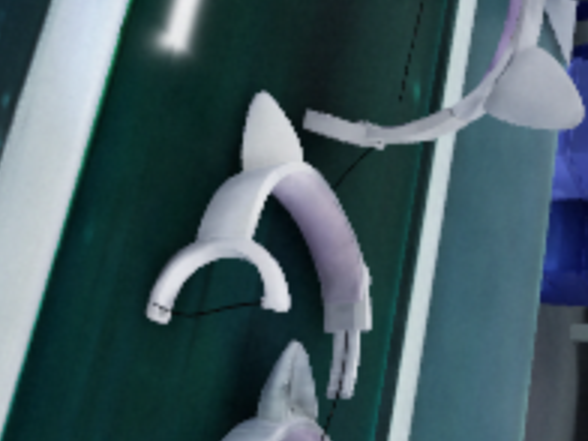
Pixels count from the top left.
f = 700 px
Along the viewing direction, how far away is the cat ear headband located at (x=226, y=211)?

13.4 in

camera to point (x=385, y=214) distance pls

21.8 in

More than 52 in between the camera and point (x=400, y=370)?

No

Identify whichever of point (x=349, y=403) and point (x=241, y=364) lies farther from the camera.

Point (x=349, y=403)

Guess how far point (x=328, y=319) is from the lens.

17.9 in

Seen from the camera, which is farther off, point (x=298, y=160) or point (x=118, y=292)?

Point (x=298, y=160)

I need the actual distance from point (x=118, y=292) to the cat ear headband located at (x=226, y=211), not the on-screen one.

2.6 in

